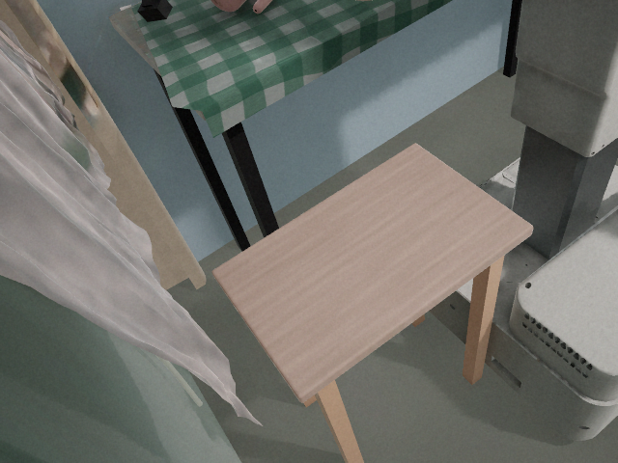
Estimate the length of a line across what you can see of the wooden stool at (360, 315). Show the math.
True size: about 41.6 cm
Opposite edges: (279, 372), (513, 212)
Size in pixels = sqrt((513 - 279)^2 + (372 - 212)^2) = 283 px
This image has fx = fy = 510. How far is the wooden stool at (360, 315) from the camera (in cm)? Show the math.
Distance from the camera = focal length * true size / size in pixels = 510 * 41.6 / 283 = 75.0 cm
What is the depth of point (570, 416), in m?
0.939
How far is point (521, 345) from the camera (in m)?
0.945
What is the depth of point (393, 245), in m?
0.774
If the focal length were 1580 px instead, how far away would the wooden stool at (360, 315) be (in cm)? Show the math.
Distance from the camera = focal length * true size / size in pixels = 1580 * 41.6 / 283 = 232.3 cm
